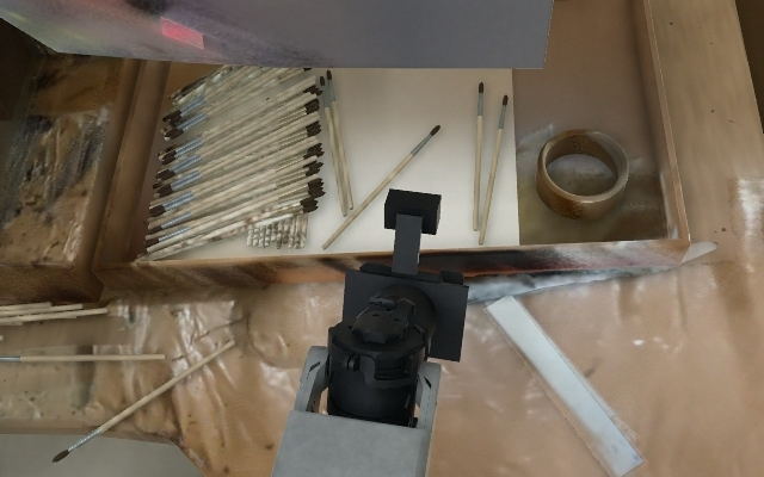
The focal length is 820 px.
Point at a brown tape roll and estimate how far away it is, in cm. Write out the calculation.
Location: (553, 200)
Endpoints: (537, 165), (626, 183)
Size in pixels = √((626 - 537)² + (183 - 165)²) = 91 px
Physical size ≈ 9.3 cm
Distance from the camera = focal length · physical size / size in pixels = 820 · 9.3 / 91 = 83.8 cm
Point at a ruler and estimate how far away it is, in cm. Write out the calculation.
Location: (527, 345)
Endpoints: (496, 301), (628, 471)
Size in pixels = √((628 - 496)² + (471 - 301)²) = 215 px
Physical size ≈ 20.3 cm
Distance from the camera = focal length · physical size / size in pixels = 820 · 20.3 / 215 = 77.4 cm
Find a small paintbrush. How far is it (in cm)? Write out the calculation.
Location: (241, 174)
Endpoints: (150, 216), (318, 141)
Size in pixels = √((318 - 150)² + (216 - 141)²) = 184 px
Physical size ≈ 20.4 cm
Distance from the camera = focal length · physical size / size in pixels = 820 · 20.4 / 184 = 90.9 cm
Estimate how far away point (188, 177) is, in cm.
91.9
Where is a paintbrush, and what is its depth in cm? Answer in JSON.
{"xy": [325, 100], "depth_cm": 96.8}
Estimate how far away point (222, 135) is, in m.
0.950
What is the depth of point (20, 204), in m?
0.841
